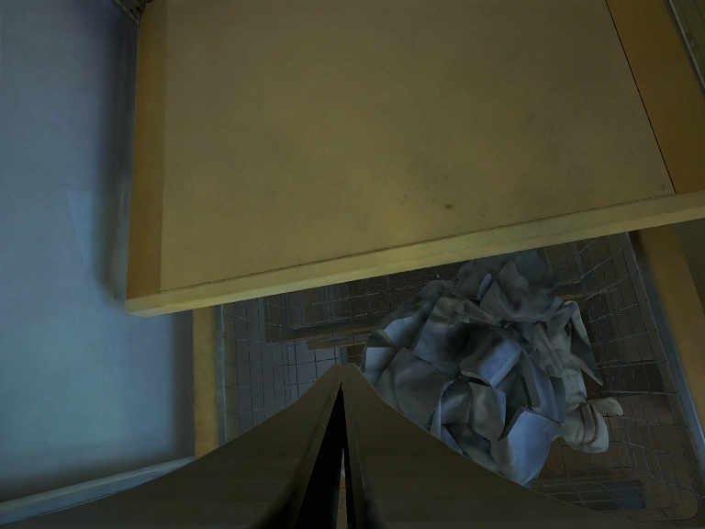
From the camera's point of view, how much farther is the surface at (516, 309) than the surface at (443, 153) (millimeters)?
77mm

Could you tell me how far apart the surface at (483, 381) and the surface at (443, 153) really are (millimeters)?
259mm

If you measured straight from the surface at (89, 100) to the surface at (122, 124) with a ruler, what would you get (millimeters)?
57mm

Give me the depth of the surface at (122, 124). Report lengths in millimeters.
620mm

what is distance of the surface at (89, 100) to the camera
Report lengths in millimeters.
567mm

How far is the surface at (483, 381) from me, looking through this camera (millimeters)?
507mm

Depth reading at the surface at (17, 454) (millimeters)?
400mm

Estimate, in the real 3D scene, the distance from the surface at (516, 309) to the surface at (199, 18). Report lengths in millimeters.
552mm

